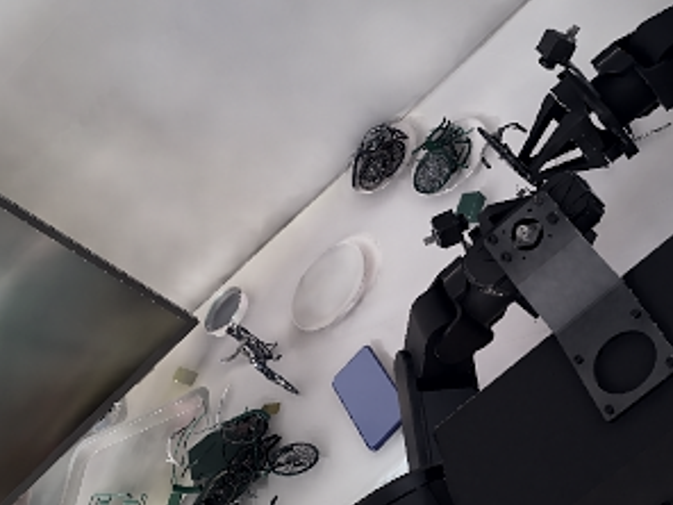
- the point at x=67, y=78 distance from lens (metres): 1.44
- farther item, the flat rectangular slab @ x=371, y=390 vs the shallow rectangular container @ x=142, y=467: shallow rectangular container
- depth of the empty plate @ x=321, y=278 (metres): 1.49
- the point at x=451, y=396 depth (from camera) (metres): 1.01
